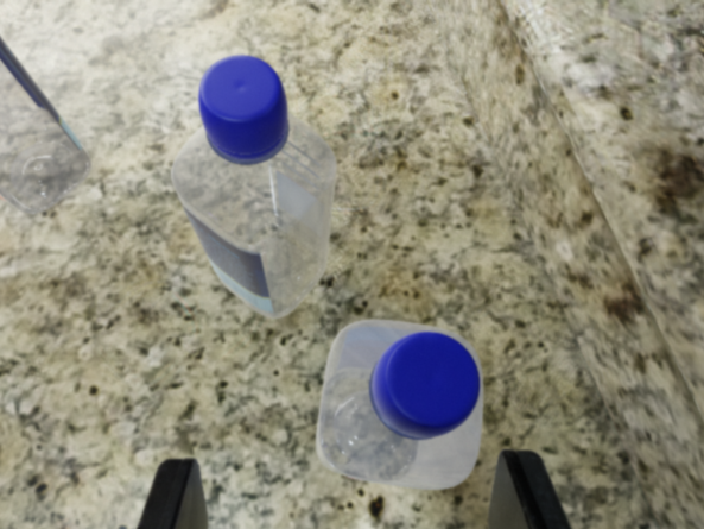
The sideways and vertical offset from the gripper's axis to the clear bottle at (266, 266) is 1.3 inches left and 0.9 inches down.
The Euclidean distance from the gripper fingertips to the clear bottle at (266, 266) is 5.8 inches.
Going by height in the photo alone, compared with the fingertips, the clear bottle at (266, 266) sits higher.
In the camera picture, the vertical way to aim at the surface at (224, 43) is up.
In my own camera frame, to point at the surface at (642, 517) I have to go down.
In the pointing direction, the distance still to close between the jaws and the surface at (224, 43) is 14.5 inches.
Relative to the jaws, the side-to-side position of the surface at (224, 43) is 3.3 inches left.
